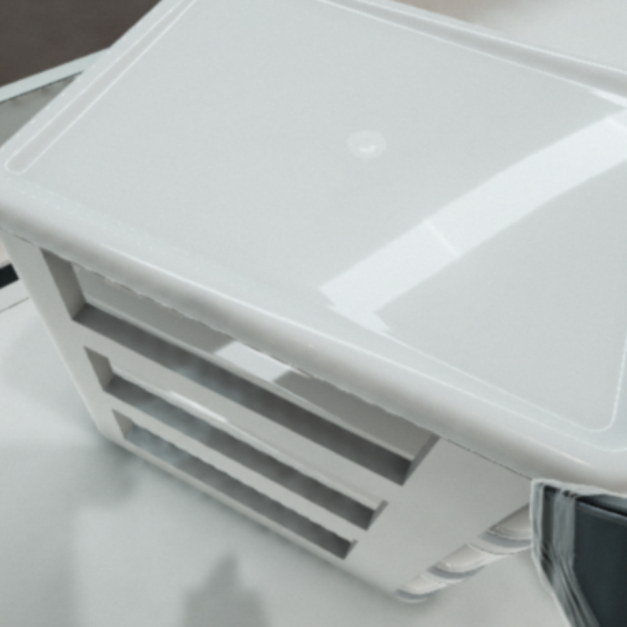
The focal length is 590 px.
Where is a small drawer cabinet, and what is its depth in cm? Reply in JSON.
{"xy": [525, 252], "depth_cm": 13.9}
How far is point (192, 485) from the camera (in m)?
0.260
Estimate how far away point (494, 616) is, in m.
0.233
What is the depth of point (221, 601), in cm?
23.5
